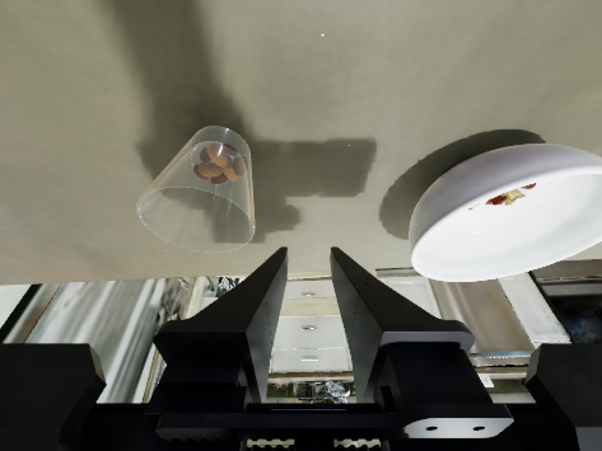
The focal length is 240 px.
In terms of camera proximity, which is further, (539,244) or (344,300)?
(539,244)

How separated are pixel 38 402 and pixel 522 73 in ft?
0.932

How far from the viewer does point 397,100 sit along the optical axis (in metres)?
0.182

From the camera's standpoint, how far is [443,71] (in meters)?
0.165

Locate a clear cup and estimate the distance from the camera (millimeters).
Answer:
(194, 181), 141 millimeters

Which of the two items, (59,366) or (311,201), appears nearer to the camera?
(59,366)

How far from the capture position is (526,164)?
15.9cm

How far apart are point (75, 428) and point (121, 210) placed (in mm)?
283

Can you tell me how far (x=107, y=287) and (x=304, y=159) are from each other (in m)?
0.679

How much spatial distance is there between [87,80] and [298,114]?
151 mm

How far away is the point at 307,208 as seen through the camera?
0.930ft

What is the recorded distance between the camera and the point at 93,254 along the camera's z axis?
0.364m

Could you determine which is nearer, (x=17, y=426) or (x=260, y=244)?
(x=17, y=426)

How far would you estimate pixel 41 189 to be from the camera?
0.256 m

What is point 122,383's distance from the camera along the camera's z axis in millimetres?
672

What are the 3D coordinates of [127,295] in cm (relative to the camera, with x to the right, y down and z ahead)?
(-48.6, 19.6, 69.6)

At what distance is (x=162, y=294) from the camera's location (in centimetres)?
85.3

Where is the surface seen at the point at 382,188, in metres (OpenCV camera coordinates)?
(0.088, -0.040, 0.257)

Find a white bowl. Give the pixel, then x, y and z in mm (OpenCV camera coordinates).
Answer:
[480,244], at (208, 22, 278)
